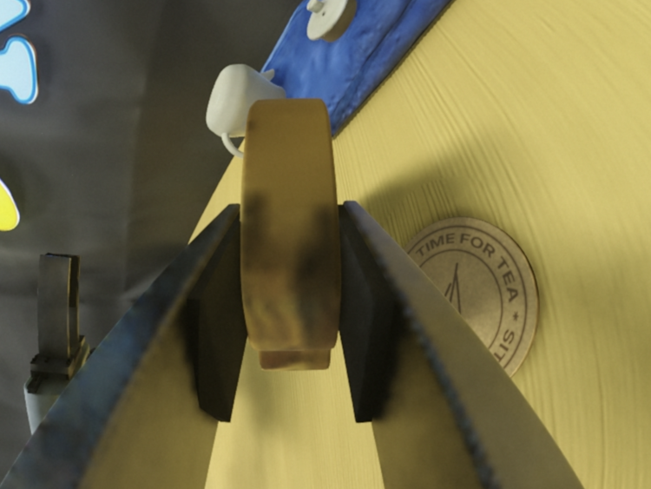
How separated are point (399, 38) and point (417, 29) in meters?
0.02

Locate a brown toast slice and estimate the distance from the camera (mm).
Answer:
[278, 328], 75 mm

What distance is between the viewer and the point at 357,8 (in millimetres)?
211

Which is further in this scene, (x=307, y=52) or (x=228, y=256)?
(x=307, y=52)

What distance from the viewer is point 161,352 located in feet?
0.10

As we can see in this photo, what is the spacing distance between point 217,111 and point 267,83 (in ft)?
0.20

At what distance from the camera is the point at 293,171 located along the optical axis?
7.6cm

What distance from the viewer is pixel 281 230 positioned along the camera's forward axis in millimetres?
72

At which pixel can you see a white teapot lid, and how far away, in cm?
[327,23], 21.6 cm

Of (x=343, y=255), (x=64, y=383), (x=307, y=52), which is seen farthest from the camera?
(x=307, y=52)

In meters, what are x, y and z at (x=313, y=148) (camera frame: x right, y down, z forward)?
(-0.003, -0.025, 0.079)

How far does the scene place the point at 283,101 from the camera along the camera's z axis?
0.303ft

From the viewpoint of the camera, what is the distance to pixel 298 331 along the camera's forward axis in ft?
0.25

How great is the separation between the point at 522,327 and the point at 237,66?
0.33 meters

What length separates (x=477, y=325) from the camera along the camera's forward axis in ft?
0.45

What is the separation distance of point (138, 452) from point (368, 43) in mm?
255

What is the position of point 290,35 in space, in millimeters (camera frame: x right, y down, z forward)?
(-33, -233, 291)

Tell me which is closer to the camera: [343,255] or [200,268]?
[200,268]

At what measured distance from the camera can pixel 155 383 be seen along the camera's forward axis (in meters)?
0.03
